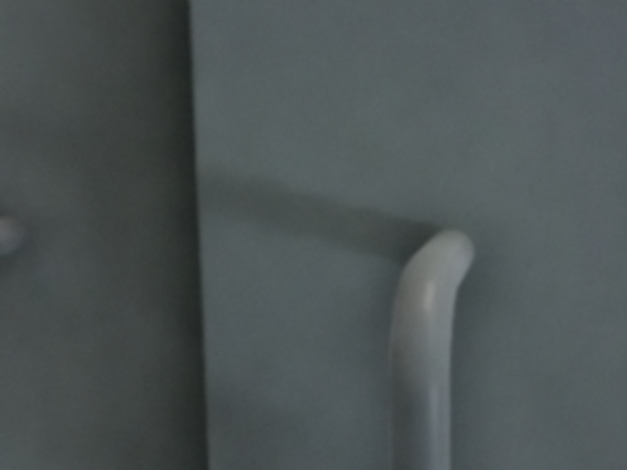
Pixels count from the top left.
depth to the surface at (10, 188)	0.139 m.
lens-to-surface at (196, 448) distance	0.136 m.
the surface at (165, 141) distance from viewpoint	0.131 m.
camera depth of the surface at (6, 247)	0.135 m.
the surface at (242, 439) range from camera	0.119 m.
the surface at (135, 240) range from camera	0.134 m.
